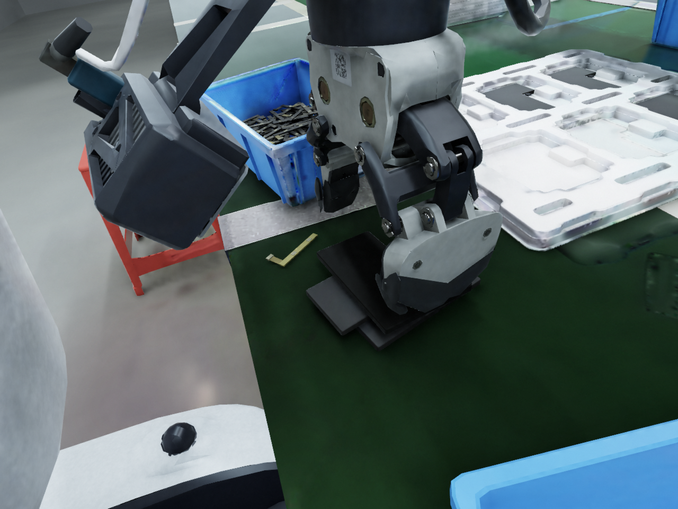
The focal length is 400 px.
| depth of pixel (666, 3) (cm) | 51 |
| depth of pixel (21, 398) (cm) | 18 |
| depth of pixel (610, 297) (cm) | 24 |
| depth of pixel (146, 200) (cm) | 11 |
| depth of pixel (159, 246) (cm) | 157 |
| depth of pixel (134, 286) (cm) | 135 |
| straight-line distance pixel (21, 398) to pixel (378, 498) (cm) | 16 |
